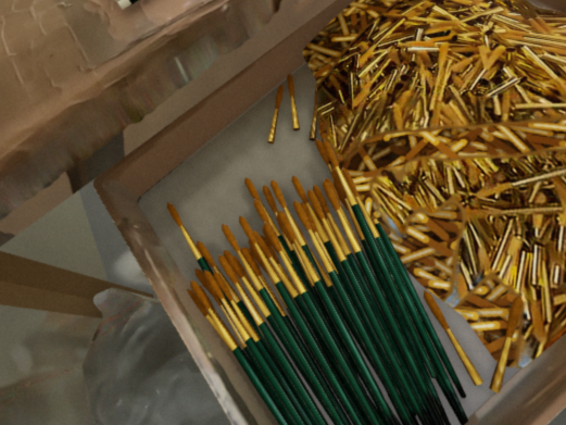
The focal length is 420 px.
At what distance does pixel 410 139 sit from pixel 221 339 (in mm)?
225

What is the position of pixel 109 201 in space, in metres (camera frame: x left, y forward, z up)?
(0.153, 0.363, 0.013)

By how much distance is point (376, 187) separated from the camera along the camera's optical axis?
1.188 feet

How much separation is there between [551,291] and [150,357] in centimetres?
53.4

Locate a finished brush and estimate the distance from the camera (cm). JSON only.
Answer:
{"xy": [369, 276], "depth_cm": 33.9}

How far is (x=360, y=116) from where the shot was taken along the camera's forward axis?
0.37m

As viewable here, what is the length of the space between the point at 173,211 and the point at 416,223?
0.701 ft

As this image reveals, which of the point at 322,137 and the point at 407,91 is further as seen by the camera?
the point at 322,137

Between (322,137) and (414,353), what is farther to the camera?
(322,137)

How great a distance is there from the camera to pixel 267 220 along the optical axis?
1.228ft

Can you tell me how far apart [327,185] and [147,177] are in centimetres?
17.5

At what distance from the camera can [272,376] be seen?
0.34 metres

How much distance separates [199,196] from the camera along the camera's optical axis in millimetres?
408

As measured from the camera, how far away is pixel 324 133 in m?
0.39

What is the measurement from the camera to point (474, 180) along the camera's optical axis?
1.083 feet

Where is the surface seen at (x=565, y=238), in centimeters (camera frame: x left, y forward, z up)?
(-19.4, 31.4, -1.3)

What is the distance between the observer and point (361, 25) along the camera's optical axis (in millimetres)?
380

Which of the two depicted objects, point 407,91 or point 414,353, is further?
point 407,91
